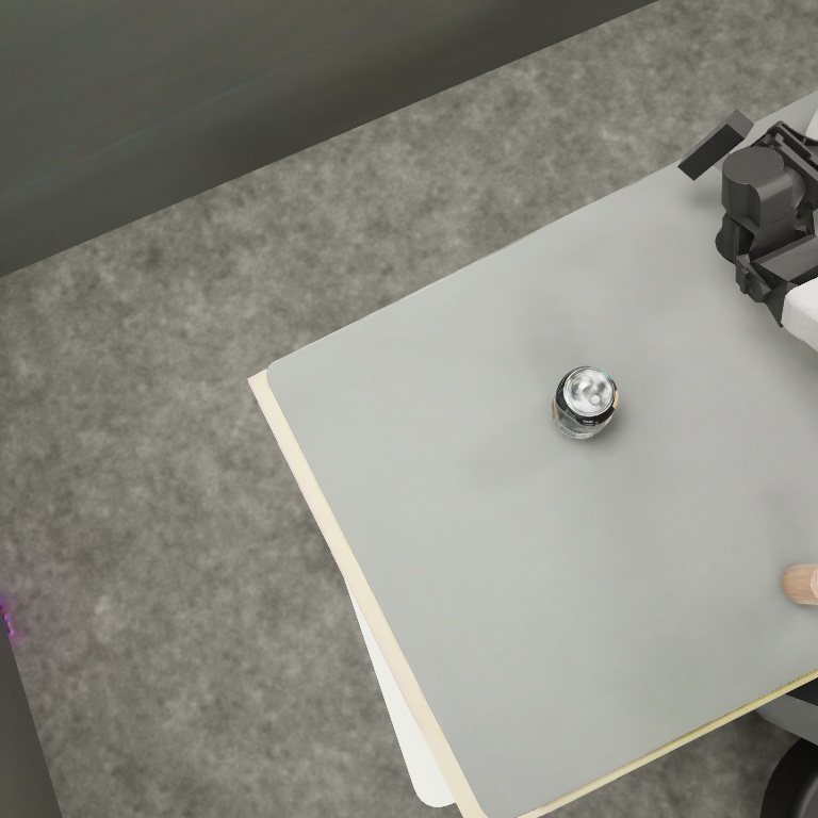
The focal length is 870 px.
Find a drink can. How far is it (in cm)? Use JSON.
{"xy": [579, 418], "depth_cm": 95.2}
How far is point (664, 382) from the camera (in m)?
1.058
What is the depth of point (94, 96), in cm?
157.5
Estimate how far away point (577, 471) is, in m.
1.046
